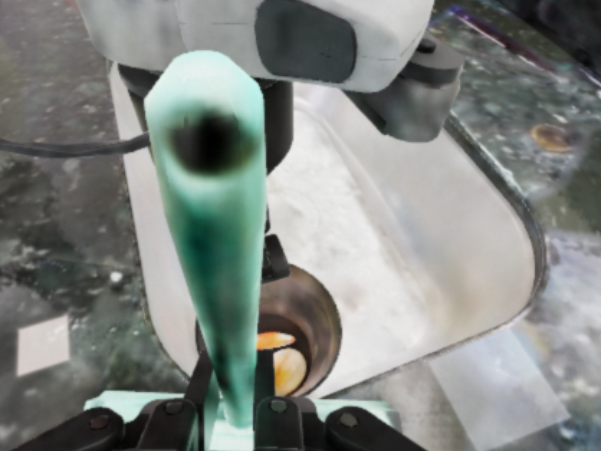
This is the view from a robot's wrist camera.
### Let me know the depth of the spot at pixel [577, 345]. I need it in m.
0.258 metres

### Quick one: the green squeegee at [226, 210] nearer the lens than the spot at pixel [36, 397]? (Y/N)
Y

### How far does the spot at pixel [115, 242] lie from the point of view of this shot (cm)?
27.8 centimetres

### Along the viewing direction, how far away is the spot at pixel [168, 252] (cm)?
42.9 centimetres

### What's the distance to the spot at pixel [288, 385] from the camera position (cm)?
31.0 centimetres

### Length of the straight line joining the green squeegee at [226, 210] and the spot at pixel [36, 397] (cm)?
23.1 centimetres

